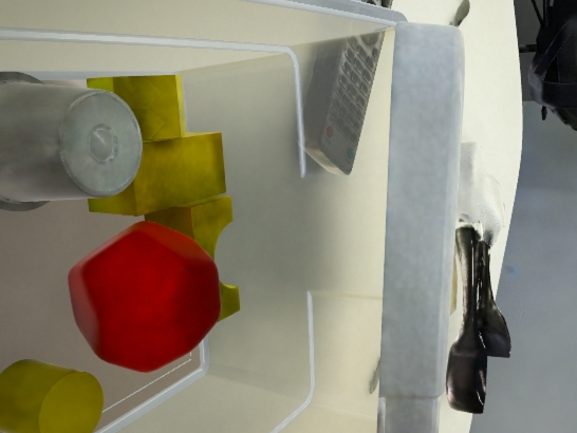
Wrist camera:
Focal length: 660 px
Could you tell me the width of the red toy? Measure in centimetres. No need to be exact. Say it as you would aloud.
=> Six centimetres
Between the short yellow cylinder seen at (49, 418) and the red toy seen at (145, 311), what's the distance? Measure in centimetres. No need to be exact. Say it as you would aloud.
=> Five centimetres
